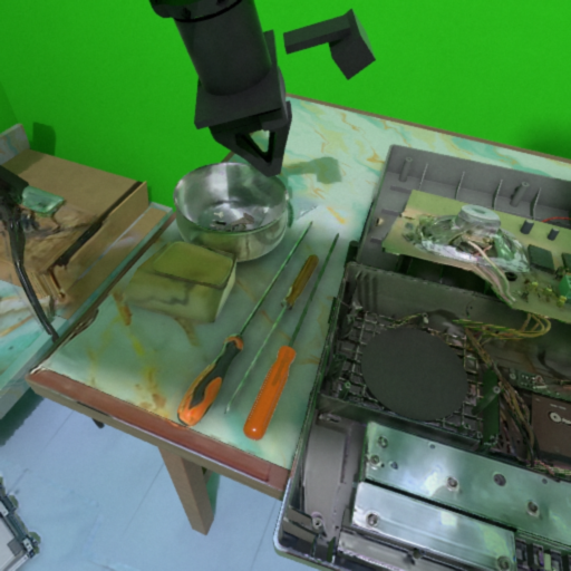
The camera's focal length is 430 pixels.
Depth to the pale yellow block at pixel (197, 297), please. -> 410 millimetres
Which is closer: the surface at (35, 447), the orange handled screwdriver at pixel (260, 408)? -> The orange handled screwdriver at pixel (260, 408)
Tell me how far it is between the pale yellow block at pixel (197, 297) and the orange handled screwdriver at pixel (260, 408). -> 128 millimetres
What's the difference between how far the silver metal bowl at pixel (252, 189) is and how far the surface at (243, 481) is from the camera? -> 191 millimetres
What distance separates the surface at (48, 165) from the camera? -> 1293 millimetres
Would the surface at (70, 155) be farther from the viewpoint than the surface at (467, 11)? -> Yes
